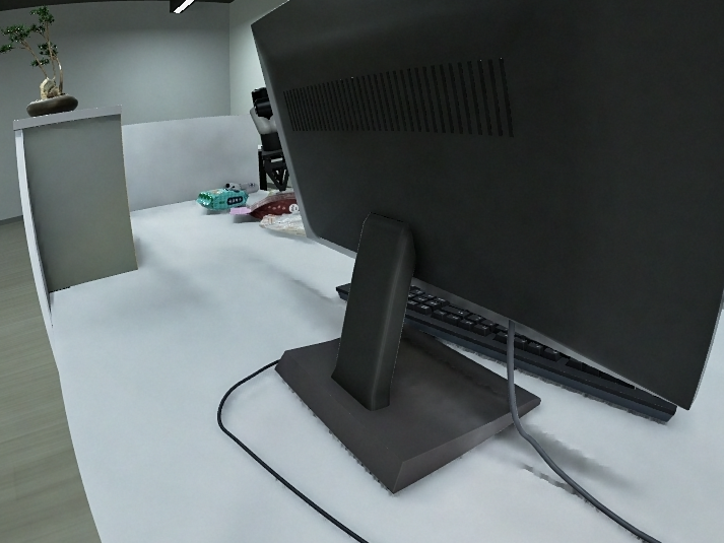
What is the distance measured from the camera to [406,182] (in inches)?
11.56

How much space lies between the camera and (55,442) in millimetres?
1237

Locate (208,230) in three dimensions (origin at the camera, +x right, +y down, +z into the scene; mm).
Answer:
(-366, -97, 1001)

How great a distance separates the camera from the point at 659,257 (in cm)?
17.5

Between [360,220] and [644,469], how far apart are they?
0.315 meters

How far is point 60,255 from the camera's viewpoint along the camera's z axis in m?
0.633

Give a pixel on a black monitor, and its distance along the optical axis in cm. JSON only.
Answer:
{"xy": [566, 17], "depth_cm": 15.2}

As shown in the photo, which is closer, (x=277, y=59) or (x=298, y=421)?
(x=298, y=421)

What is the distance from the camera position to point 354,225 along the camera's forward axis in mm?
382

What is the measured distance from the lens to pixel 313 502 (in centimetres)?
26.8

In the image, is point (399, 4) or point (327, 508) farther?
point (327, 508)

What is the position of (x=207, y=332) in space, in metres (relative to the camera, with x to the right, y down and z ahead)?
(-0.190, 0.075, 0.513)

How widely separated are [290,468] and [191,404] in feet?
0.424

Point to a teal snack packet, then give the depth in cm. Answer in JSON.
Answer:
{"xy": [221, 196], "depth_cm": 119.3}

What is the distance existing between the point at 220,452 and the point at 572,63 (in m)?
0.348

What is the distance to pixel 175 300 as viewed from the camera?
60.4cm

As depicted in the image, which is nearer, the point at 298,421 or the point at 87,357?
the point at 298,421

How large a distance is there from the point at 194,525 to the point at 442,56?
327mm

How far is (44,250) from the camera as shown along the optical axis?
0.611 meters

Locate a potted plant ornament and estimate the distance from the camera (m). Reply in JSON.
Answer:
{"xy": [47, 107], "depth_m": 0.888}
